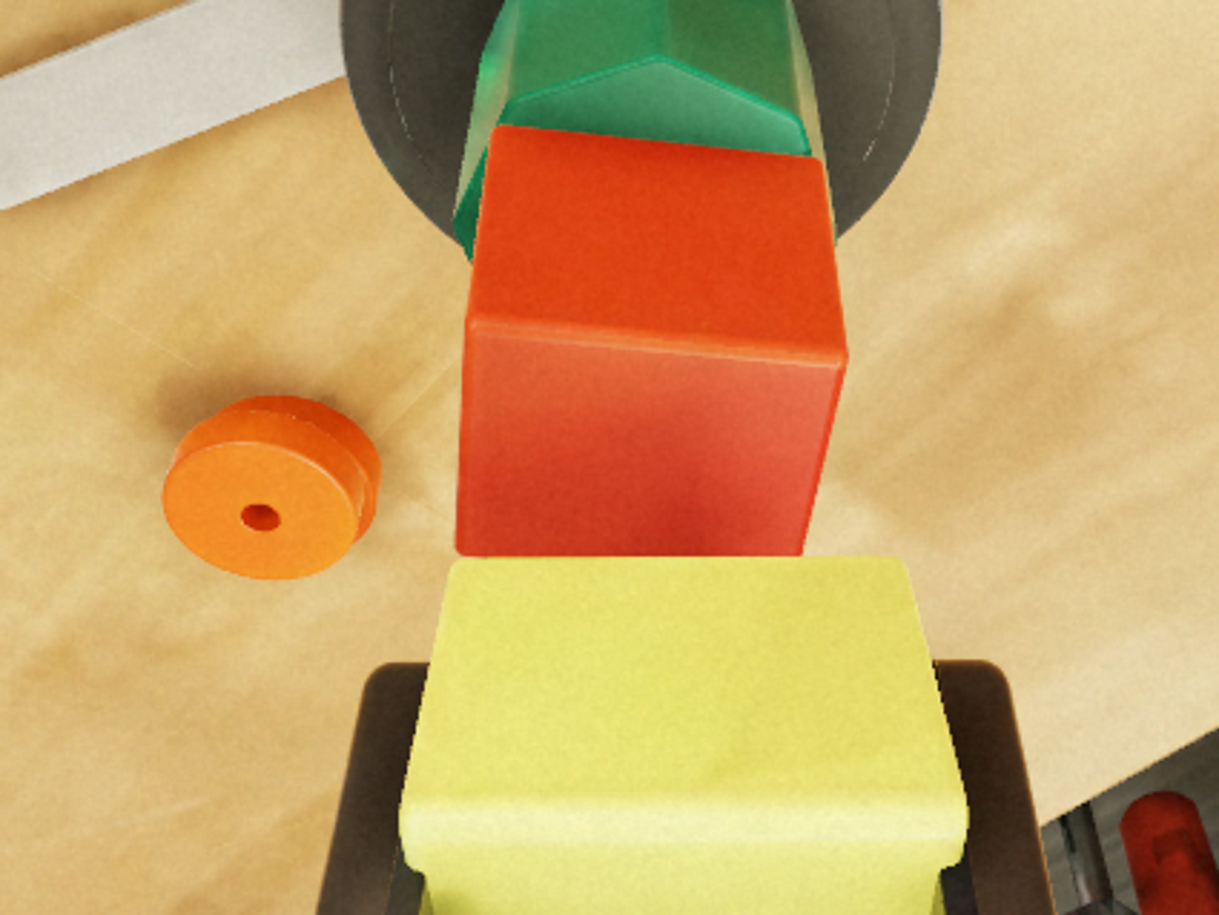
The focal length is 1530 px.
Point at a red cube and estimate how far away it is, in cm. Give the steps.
Position in the image: (695, 357)
Edges: (462, 340), (848, 358)
Size in pixels = √((848 - 462)² + (358 - 340)²) = 386 px
Real size ≈ 3.2 cm
Depth = focal length · real size / size in pixels = 1530 · 3.2 / 386 = 12.7 cm
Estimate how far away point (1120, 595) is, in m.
0.338
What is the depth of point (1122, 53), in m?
0.250
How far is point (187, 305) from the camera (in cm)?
28.1
